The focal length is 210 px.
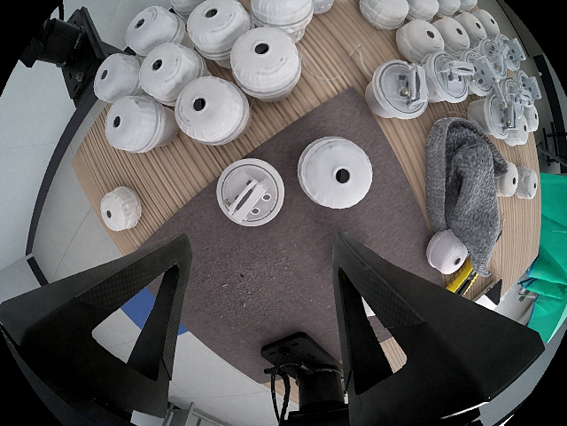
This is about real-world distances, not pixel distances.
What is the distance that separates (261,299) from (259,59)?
22.2 cm

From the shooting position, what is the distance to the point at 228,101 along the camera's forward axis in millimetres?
111

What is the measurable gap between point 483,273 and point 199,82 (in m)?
0.308

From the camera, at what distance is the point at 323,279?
0.211 meters

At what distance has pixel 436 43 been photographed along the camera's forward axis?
0.366 feet

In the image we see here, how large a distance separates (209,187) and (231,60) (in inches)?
4.55

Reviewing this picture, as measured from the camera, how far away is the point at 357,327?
64 mm

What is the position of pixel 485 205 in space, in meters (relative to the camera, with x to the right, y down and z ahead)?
(0.209, -0.008, 0.147)

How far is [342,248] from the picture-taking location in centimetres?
7.3

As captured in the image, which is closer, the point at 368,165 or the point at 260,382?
the point at 368,165

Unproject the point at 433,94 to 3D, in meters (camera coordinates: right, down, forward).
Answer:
(0.137, -0.108, 0.137)

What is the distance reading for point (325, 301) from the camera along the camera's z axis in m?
0.219

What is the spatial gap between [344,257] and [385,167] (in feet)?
0.466

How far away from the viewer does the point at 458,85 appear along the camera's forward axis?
0.114m

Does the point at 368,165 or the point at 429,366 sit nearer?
the point at 429,366

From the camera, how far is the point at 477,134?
0.144m

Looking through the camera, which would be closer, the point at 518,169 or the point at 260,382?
the point at 518,169
